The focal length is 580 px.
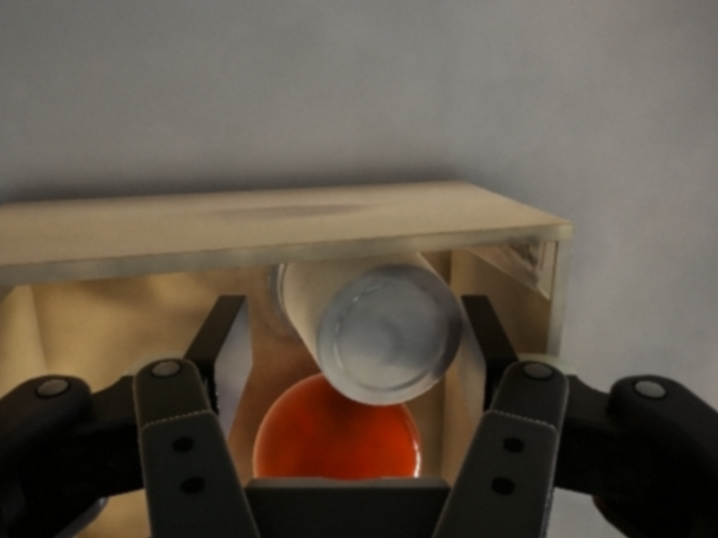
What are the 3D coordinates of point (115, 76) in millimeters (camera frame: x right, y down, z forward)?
(-64, -51, 153)

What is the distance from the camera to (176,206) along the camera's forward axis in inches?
5.87

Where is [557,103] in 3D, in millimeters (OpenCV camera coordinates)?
(64, -53, 187)

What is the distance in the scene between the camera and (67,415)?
10.0 cm

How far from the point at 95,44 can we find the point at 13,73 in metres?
0.021

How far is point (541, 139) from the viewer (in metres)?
0.189

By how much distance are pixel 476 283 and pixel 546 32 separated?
0.265ft

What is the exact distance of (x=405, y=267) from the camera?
0.447ft

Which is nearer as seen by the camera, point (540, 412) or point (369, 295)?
point (540, 412)

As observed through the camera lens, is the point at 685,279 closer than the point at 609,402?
No

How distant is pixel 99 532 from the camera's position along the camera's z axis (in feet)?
0.612

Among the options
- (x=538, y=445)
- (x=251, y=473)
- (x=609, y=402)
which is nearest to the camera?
(x=538, y=445)

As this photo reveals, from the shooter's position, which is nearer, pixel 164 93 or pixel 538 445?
pixel 538 445

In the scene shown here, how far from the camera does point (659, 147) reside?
201 mm

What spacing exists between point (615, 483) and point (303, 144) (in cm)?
11.8

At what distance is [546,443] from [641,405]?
2.7cm

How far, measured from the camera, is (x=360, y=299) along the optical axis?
5.38 inches

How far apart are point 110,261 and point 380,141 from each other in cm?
9.5

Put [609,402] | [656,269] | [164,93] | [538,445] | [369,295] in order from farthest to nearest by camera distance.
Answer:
[656,269] > [164,93] > [369,295] > [609,402] > [538,445]

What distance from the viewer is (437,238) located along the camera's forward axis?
4.79 inches

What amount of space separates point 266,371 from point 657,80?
0.161 metres

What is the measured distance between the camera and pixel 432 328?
14.4 cm

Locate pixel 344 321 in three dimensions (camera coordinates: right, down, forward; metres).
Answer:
(-0.003, 0.012, 0.137)
